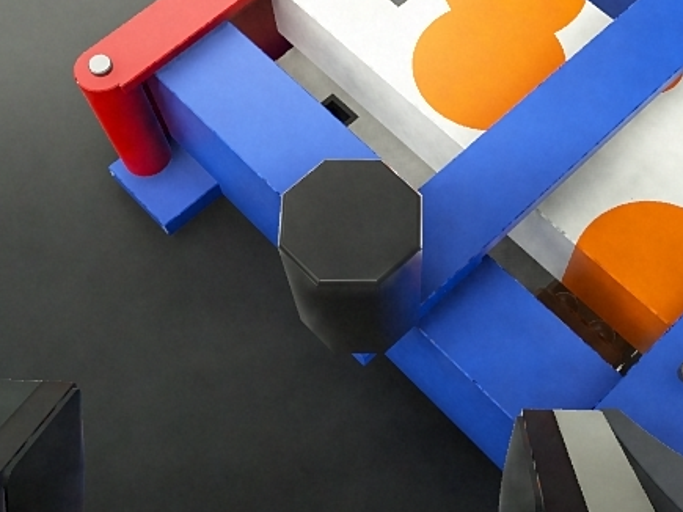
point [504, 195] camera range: 17.5 centimeters.
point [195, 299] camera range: 22.1 centimeters.
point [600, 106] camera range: 18.2 centimeters.
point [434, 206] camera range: 17.5 centimeters.
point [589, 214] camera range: 17.9 centimeters.
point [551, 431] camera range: 9.9 centimeters.
